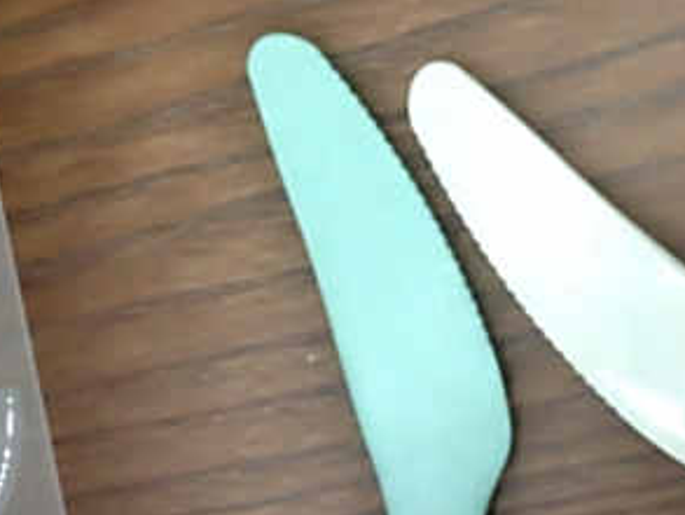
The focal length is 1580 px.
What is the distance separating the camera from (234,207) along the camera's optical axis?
0.809 feet

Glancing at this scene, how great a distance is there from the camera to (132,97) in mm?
252

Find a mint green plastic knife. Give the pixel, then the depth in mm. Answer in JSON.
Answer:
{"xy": [440, 415], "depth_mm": 230}

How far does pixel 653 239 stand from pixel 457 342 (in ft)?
0.10

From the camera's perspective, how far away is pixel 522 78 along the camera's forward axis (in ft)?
0.77

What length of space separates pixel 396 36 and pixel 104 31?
4.8 centimetres

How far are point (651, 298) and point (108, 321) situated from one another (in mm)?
85

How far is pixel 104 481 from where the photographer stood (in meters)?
0.25

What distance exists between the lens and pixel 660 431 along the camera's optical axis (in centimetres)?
22.2

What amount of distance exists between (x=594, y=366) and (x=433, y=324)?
0.079 ft

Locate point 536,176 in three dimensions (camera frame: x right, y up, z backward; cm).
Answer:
(2.8, 1.2, -22.8)

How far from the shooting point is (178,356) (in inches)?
9.78

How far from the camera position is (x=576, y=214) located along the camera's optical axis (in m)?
0.23

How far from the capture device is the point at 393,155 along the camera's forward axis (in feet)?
0.77

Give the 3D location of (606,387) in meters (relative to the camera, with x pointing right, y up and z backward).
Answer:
(0.038, -0.018, -0.225)
